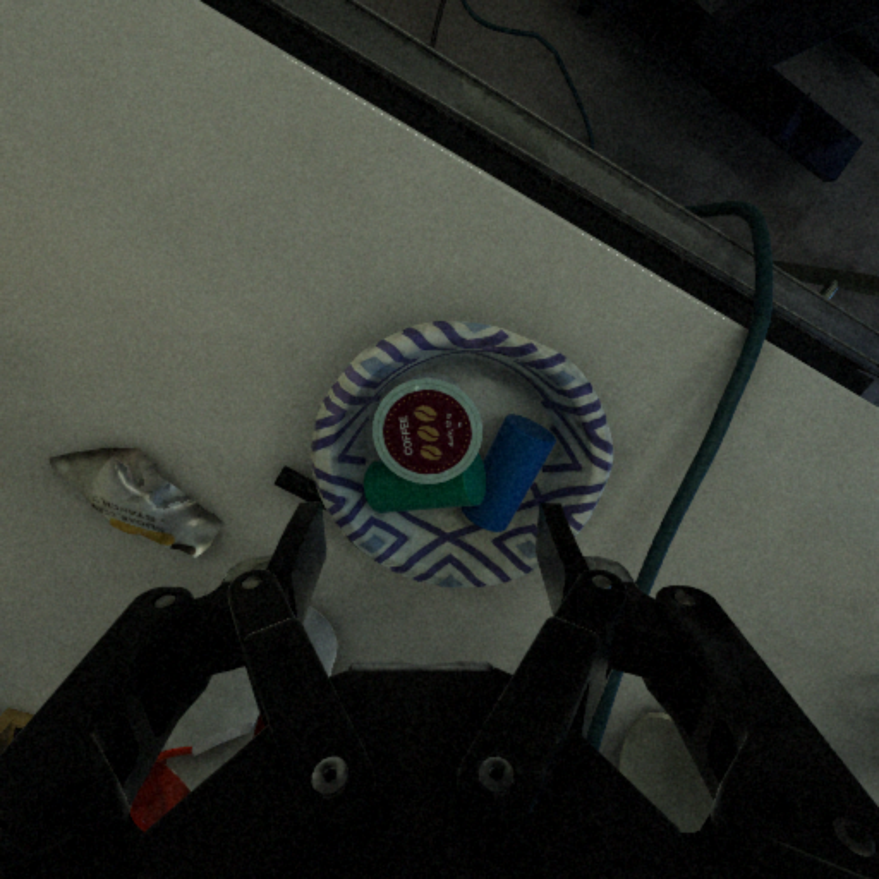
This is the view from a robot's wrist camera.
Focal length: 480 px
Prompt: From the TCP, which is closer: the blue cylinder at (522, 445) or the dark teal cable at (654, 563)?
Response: the blue cylinder

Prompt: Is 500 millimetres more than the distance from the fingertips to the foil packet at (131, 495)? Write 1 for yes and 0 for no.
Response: 1

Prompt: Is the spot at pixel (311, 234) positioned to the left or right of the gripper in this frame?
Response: left

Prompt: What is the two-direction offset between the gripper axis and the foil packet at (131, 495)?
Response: left by 168 millimetres and down by 43 millimetres

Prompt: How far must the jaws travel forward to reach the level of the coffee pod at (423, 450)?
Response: 56 millimetres

